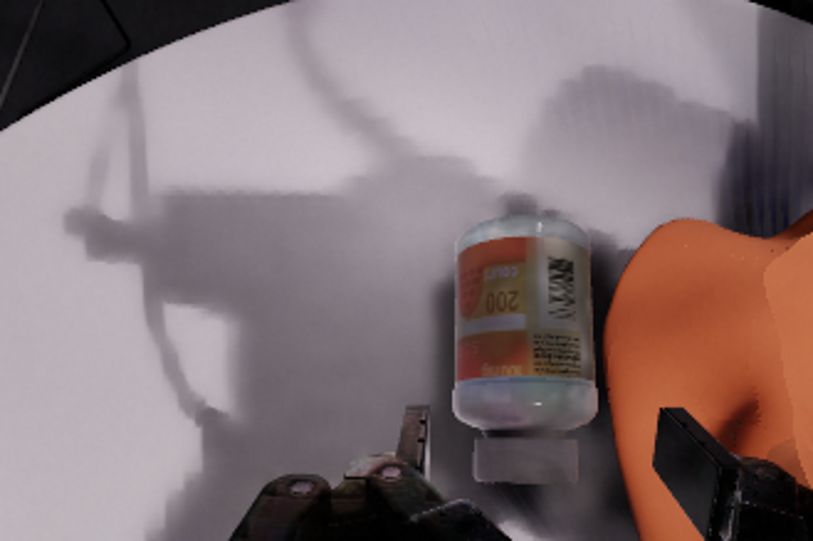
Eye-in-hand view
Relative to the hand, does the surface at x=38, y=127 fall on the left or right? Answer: Confirmed: left.
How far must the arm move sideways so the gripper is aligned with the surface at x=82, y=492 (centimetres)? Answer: Estimate: 16.0 centimetres left.
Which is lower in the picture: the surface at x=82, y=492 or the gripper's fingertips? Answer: The surface at x=82, y=492 is lower in the picture.
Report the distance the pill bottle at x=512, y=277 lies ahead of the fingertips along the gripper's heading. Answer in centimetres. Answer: Approx. 3.2 centimetres.
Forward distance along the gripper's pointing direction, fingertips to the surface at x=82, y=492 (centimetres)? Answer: The surface at x=82, y=492: 1.5 centimetres.
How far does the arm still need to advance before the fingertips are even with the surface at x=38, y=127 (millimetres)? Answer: Still 74 millimetres.
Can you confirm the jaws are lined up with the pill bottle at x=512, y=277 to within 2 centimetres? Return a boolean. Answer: False
